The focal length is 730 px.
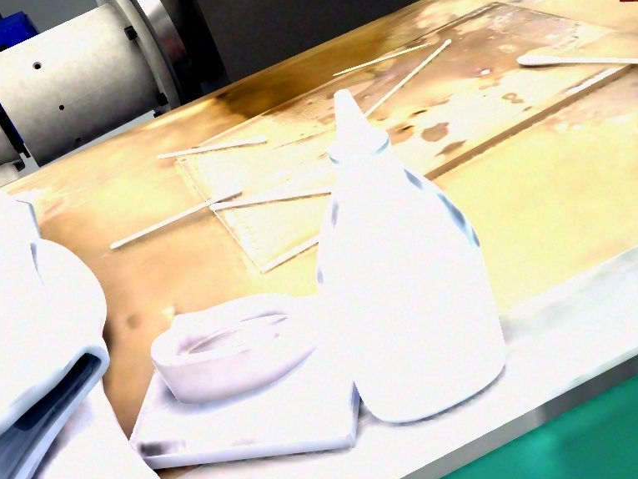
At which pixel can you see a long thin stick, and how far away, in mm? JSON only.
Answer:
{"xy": [444, 46], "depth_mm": 394}

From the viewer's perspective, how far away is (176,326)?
227mm

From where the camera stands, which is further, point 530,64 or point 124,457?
point 530,64

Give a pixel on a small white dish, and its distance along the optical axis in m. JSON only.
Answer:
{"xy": [258, 325], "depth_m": 0.227}

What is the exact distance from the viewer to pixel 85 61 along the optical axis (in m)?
0.569

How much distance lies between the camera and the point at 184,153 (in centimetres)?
38.8

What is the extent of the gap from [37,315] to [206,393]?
0.053 m

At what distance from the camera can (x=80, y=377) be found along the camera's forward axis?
193mm

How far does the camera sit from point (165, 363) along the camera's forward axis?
0.211m

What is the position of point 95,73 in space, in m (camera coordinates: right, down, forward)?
(-0.174, -0.130, 0.572)

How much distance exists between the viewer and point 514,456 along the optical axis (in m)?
0.187

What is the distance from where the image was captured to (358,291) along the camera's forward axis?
0.562 feet

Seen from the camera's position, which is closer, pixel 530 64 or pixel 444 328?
pixel 444 328

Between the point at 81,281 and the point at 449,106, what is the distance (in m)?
0.180

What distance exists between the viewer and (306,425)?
0.199 meters

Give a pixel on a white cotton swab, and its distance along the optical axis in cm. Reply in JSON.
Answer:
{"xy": [293, 195], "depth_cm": 31.0}

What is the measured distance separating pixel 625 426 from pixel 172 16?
50.6 cm

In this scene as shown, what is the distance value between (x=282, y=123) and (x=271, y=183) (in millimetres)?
63

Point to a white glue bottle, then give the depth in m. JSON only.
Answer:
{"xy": [408, 323], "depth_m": 0.176}

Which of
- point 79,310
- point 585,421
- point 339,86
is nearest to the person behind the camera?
point 585,421

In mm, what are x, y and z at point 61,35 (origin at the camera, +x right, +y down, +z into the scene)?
(-202, -160, 575)
